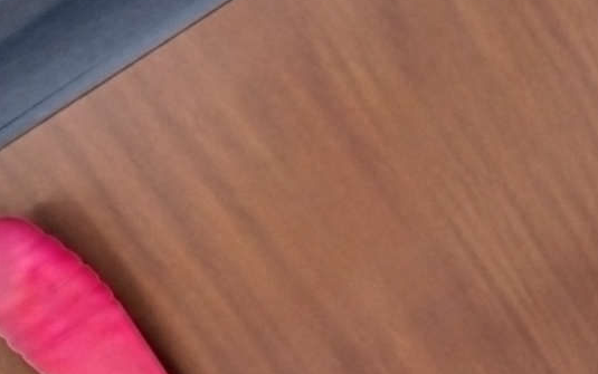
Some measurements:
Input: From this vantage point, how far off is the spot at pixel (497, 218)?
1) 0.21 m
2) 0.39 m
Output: 1)
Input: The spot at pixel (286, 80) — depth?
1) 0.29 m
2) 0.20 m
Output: 2)
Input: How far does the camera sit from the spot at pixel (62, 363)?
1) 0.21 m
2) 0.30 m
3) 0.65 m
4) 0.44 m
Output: 1)
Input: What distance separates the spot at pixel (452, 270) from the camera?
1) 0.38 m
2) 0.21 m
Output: 2)
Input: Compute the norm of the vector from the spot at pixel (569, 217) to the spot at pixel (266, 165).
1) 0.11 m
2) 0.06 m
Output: 2)
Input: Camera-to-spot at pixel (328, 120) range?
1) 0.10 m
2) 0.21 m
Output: 2)
